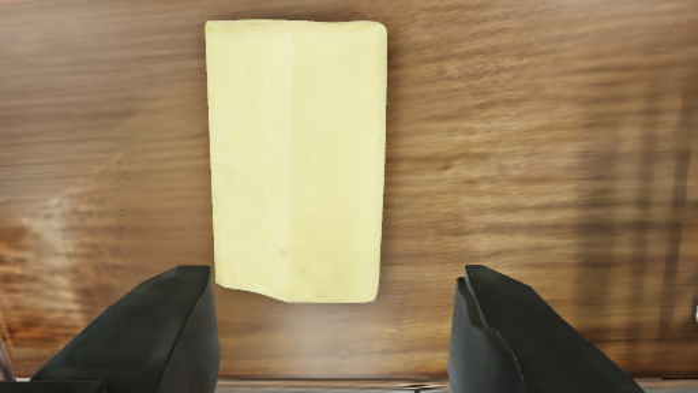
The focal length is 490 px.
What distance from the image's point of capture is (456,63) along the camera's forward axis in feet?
0.561

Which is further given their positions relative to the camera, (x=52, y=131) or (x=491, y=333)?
(x=52, y=131)

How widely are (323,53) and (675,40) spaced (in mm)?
116

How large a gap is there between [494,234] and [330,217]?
64 millimetres

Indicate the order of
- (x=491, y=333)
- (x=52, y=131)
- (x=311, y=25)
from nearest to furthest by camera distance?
(x=491, y=333) < (x=311, y=25) < (x=52, y=131)

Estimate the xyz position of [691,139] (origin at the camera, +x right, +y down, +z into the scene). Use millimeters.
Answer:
(120, -20, 172)

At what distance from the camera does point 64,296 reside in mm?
221

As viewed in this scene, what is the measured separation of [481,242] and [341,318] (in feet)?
0.221

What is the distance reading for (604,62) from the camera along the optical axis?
0.545 feet

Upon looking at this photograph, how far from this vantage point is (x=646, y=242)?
0.610 feet

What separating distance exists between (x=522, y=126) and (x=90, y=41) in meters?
0.161

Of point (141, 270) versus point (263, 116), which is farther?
point (141, 270)

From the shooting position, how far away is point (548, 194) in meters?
0.183

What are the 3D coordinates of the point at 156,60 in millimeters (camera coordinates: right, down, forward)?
(-71, -50, 181)

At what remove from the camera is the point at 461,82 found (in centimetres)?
17.3

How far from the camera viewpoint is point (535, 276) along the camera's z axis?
19.5 cm

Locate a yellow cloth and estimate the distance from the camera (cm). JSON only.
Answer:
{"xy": [303, 238], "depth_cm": 18.5}

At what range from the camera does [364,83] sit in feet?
0.554
